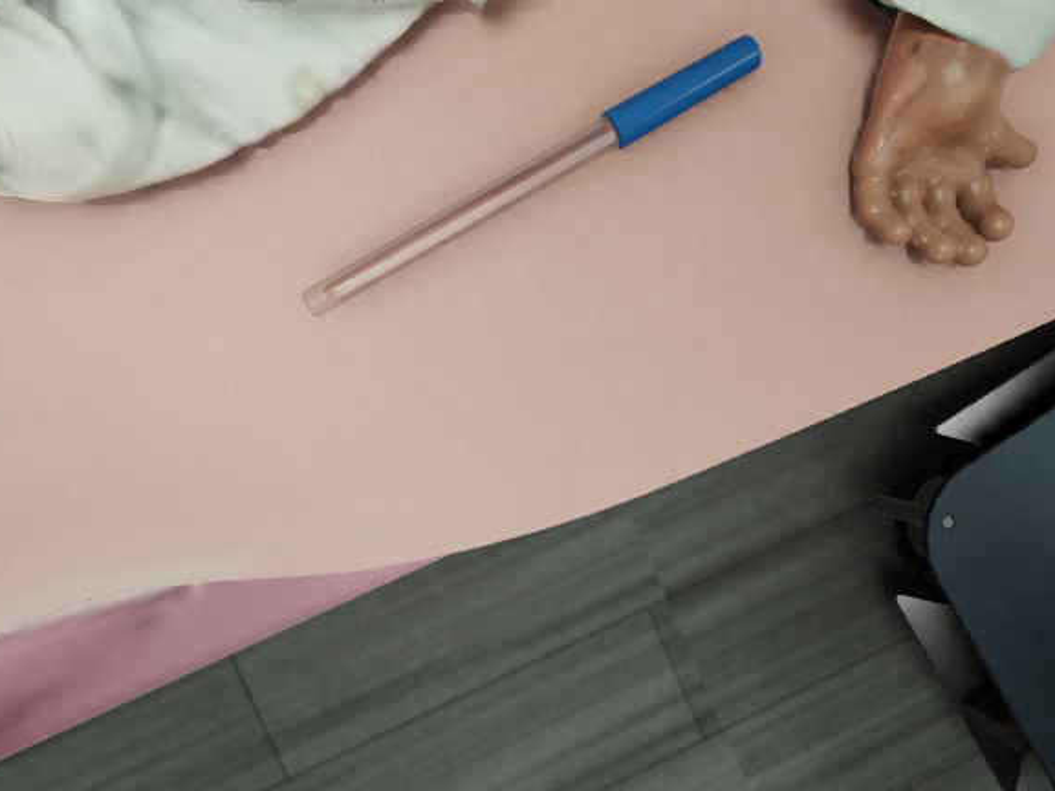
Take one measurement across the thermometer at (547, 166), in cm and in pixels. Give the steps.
True size ~ 12.4 cm
Edge pixels: (304, 302), (759, 49)
Size in the image = sqrt((759 - 304)**2 + (302 - 49)**2) = 521 px
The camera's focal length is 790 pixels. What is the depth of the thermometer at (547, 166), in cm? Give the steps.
Depth = focal length * true size / size in the image = 790 * 12.4 / 521 = 18.8 cm
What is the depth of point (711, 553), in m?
0.972
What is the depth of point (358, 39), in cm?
17.5
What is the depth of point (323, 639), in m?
0.920
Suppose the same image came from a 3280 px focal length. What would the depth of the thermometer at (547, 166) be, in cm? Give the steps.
Depth = focal length * true size / size in the image = 3280 * 12.4 / 521 = 78.1 cm
